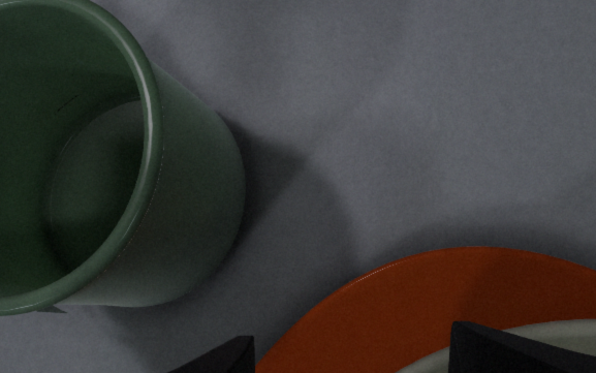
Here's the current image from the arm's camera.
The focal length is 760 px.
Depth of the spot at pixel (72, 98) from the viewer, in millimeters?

269

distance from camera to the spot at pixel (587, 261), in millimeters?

226

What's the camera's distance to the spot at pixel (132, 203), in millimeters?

186

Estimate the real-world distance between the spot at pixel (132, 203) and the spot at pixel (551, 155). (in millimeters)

129

